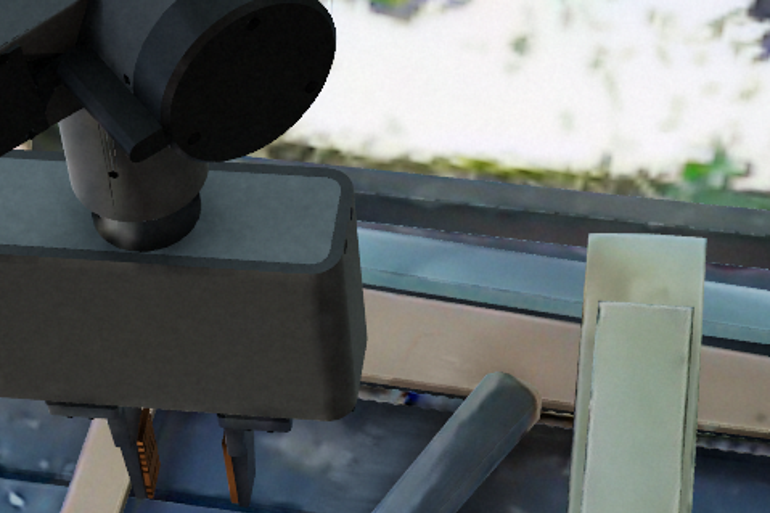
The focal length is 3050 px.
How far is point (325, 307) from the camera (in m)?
1.025
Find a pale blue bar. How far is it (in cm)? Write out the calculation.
Location: (470, 262)
Endpoints: (465, 298), (473, 246)
Apparent span = √((473 − 465)² + (298 − 246)²) = 53 px
True span ≈ 2.7 cm
Depth = focal length × true span / apparent span = 3050 × 2.7 / 53 = 155.4 cm
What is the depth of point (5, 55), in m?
0.869
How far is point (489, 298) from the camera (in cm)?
146.1
